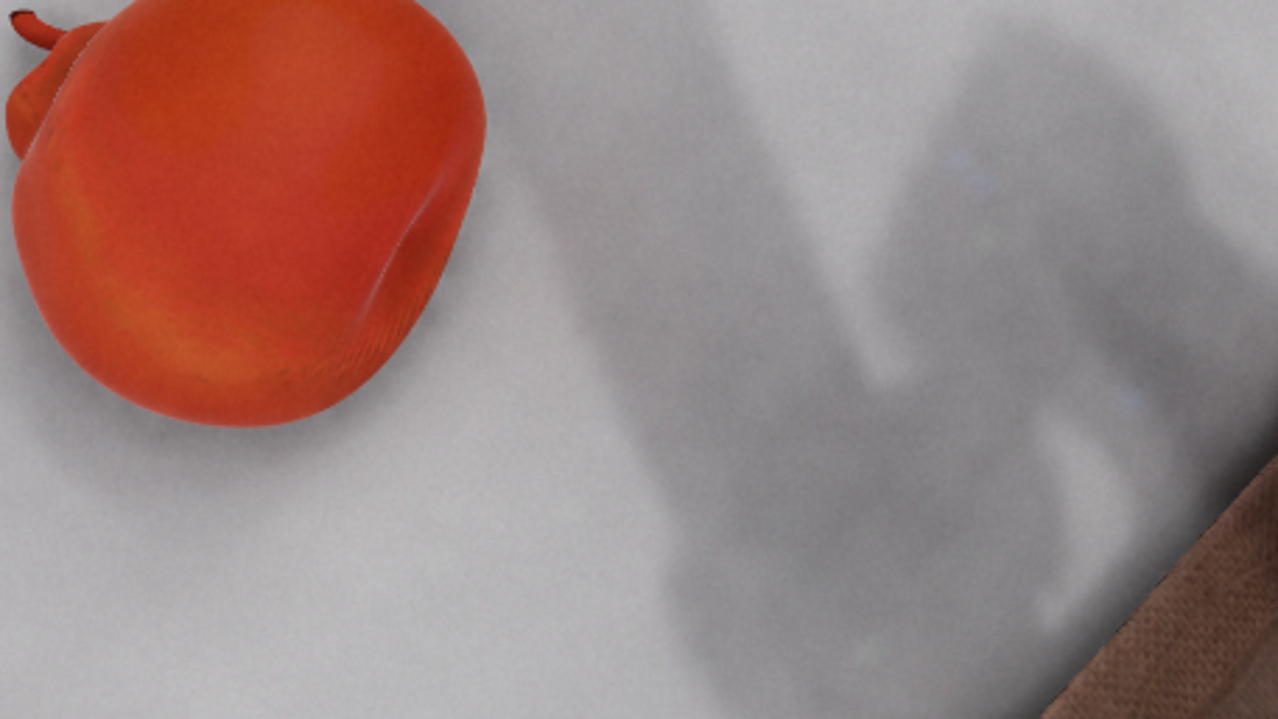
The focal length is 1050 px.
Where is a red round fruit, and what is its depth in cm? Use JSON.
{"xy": [247, 99], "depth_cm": 18.4}
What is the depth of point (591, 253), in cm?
25.1
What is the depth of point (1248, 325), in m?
0.294
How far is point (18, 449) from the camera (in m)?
0.213
